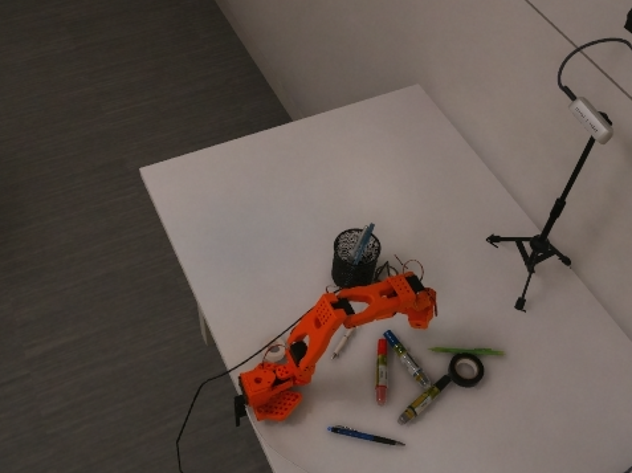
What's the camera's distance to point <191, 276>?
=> Roughly 1.43 metres.
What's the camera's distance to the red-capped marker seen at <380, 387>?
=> Roughly 1.28 metres.
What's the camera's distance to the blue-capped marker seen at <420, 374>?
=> Roughly 1.30 metres.
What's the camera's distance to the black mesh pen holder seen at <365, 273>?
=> Roughly 1.37 metres.
